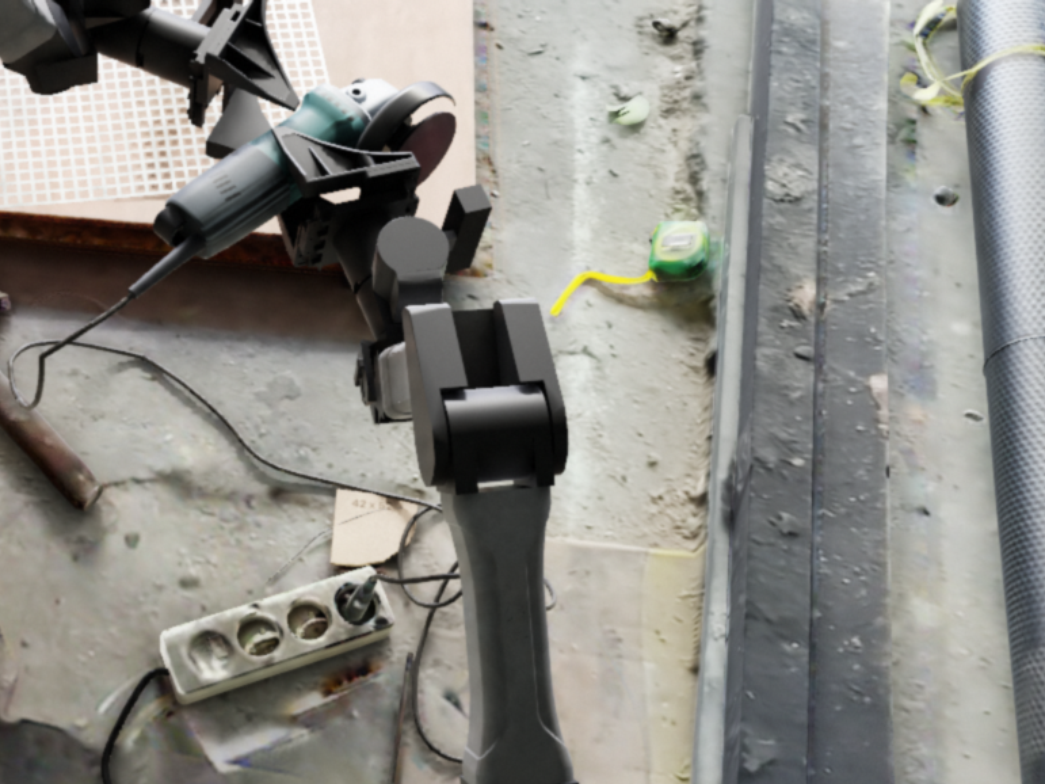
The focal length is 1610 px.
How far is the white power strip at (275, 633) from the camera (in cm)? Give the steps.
Real size ≈ 20.0 cm
Opposite edges: (168, 669), (386, 597)
Apparent size = √((386 - 168)² + (669 - 597)²) = 230 px
Distance = focal length · real size / apparent size = 1610 · 20.0 / 230 = 140.0 cm
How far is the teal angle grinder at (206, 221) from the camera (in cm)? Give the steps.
Real size ≈ 6.2 cm
Opposite edges: (183, 185), (224, 248)
Apparent size = √((224 - 183)² + (248 - 185)²) = 75 px
Distance = focal length · real size / apparent size = 1610 · 6.2 / 75 = 133.1 cm
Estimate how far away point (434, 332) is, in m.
1.061
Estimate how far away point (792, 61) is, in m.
1.738
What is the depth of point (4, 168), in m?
1.576
